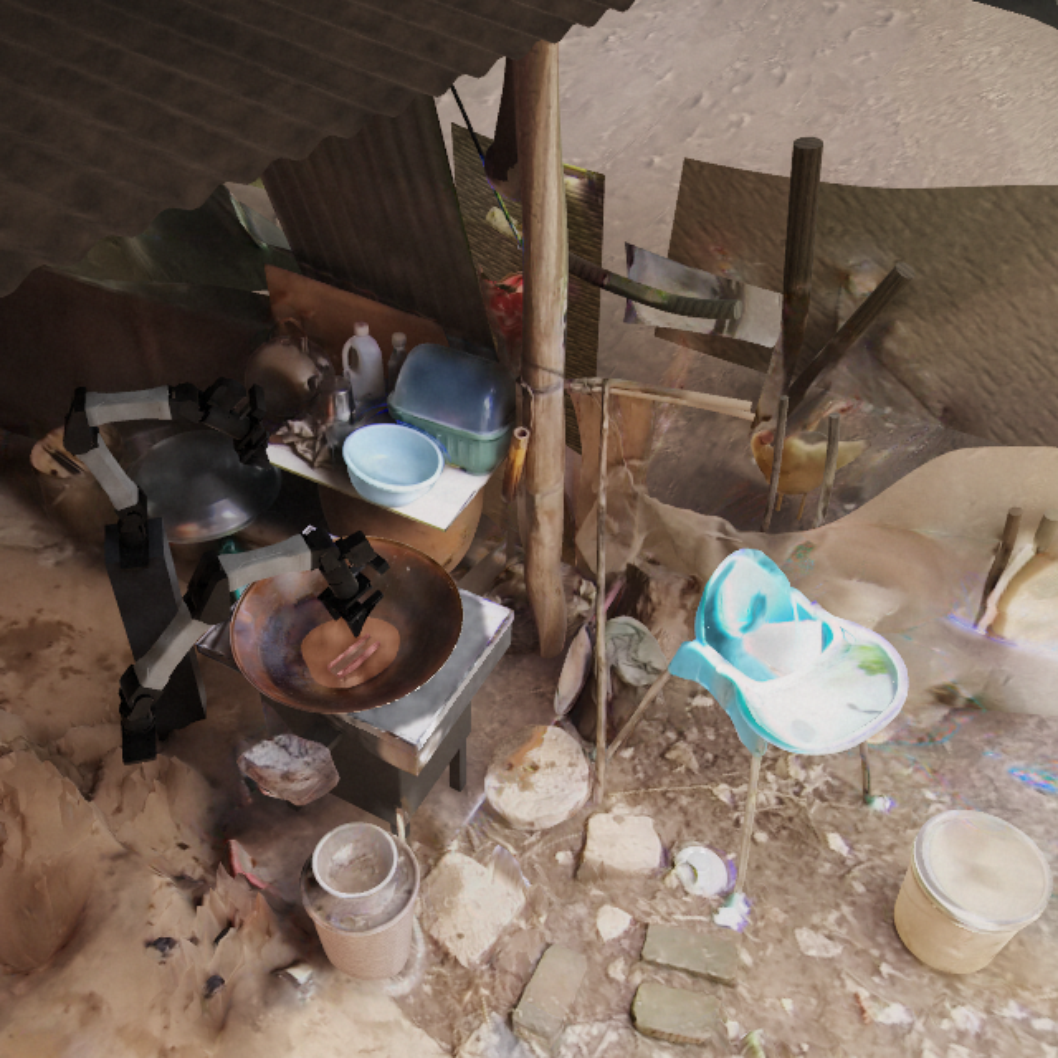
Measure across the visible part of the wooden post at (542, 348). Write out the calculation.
Physical size: about 10.2 cm
Edge pixels: (522, 349), (564, 348)
Size in the image = sqrt((564 - 522)^2 + (349 - 348)^2) = 42 px
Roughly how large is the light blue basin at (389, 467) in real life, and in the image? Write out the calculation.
Physical size: about 24.3 cm
Edge pixels: (350, 476), (438, 447)
Size in the image = sqrt((438 - 350)^2 + (476 - 447)^2) = 93 px
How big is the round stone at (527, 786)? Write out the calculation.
Physical size: about 30.7 cm
Edge pixels: (500, 814), (575, 740)
Size in the image = sqrt((575 - 500)^2 + (814 - 740)^2) = 105 px
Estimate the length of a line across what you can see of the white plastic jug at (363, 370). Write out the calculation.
Physical size: about 23.9 cm
Edge pixels: (358, 322), (367, 403)
Size in the image = sqrt((367 - 358)^2 + (403 - 322)^2) = 81 px
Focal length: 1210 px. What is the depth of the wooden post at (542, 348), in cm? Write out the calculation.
Depth = focal length * physical size / size in the image = 1210 * 10.2 / 42 = 293.9 cm
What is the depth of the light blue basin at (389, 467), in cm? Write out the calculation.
Depth = focal length * physical size / size in the image = 1210 * 24.3 / 93 = 316.2 cm
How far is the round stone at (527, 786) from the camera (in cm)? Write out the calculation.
Depth = focal length * physical size / size in the image = 1210 * 30.7 / 105 = 353.8 cm
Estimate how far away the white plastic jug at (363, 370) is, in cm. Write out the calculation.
Depth = focal length * physical size / size in the image = 1210 * 23.9 / 81 = 357.0 cm
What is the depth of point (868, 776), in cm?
335.6
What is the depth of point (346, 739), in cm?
286.6
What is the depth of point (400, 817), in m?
2.939
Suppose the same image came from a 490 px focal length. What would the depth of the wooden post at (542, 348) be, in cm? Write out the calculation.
Depth = focal length * physical size / size in the image = 490 * 10.2 / 42 = 119.0 cm
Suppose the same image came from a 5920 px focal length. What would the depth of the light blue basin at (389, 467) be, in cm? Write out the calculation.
Depth = focal length * physical size / size in the image = 5920 * 24.3 / 93 = 1546.8 cm
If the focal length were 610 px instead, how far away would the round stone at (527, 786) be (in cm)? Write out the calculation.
Depth = focal length * physical size / size in the image = 610 * 30.7 / 105 = 178.4 cm
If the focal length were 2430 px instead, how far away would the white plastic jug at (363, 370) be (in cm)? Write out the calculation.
Depth = focal length * physical size / size in the image = 2430 * 23.9 / 81 = 717.0 cm
